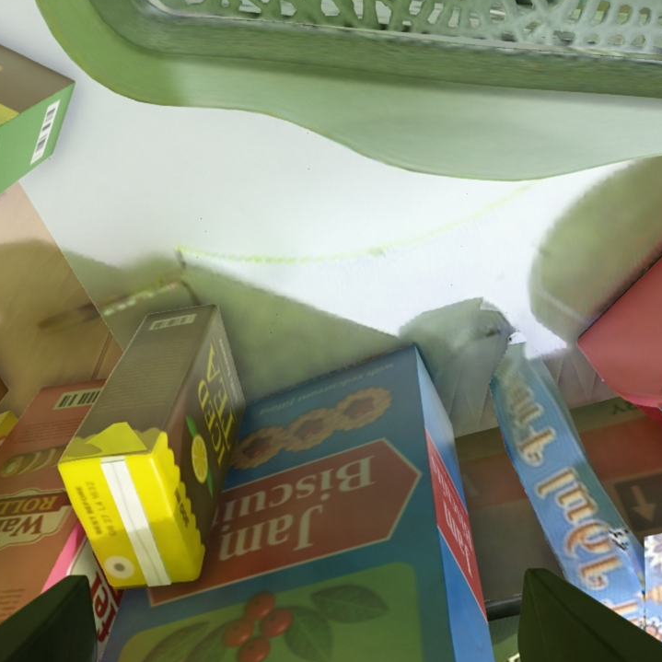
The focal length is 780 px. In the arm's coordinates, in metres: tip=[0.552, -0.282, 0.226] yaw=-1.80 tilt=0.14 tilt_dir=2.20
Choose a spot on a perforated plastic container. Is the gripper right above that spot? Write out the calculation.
Perforated plastic container: at (632, 107)
Where the gripper would land: (348, 138)
Error right in the picture ~ 0.061 m
Error up in the picture ~ 0.051 m
Picture right, in the arm's axes = (cos(yaw), sin(yaw)) = (cos(-1.80), sin(-1.80)) = (-0.227, -0.974)
Picture up, in the arm's axes = (-sin(yaw), cos(yaw)) = (0.974, -0.227)
Move = error right * picture right + error up * picture up = 0.061 * (-0.227, -0.974) + 0.051 * (0.974, -0.227) = (0.036, -0.071) m
Target = tip + move = (0.552, -0.282) + (0.036, -0.071) = (0.588, -0.353) m
Distance to move = sqrt(0.036**2 + (-0.071)**2) = 0.080 m
Lined up (within 0.02 m)? 0.080 >= 0.02, so no
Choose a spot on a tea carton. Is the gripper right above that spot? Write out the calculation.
Tea carton: at (176, 369)
Where the gripper would land: (348, 138)
Error right in the picture ~ -0.069 m
Error up in the picture ~ -0.081 m
Picture right, in the arm's axes = (cos(yaw), sin(yaw)) = (cos(-1.80), sin(-1.80)) = (-0.227, -0.974)
Picture up, in the arm's axes = (-sin(yaw), cos(yaw)) = (0.974, -0.227)
Move = error right * picture right + error up * picture up = -0.069 * (-0.227, -0.974) + (-0.081) * (0.974, -0.227) = (-0.063, 0.086) m
Target = tip + move = (0.552, -0.282) + (-0.063, 0.086) = (0.489, -0.196) m
Distance to move = sqrt((-0.063)**2 + 0.086**2) = 0.107 m
Lined up (within 0.02 m)? 0.107 >= 0.02, so no
